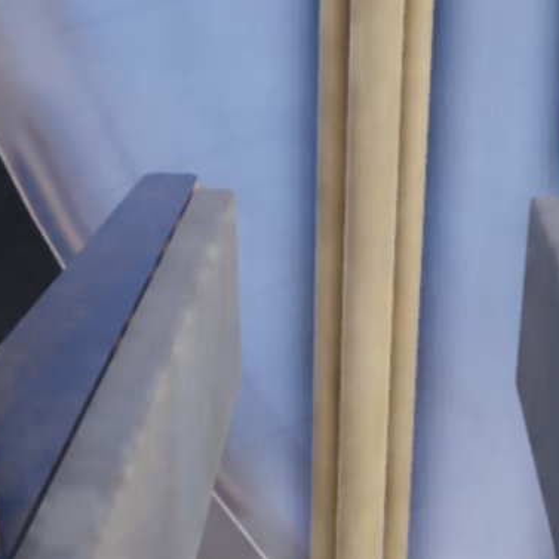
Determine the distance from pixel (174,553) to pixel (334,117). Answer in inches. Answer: Roughly 5 inches.
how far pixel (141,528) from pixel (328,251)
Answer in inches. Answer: Roughly 5 inches.
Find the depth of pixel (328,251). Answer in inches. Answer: Roughly 7 inches.
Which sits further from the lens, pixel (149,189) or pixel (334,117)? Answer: Pixel (334,117).
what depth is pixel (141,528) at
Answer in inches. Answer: Roughly 2 inches.
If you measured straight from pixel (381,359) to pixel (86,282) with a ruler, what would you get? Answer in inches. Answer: Roughly 5 inches.
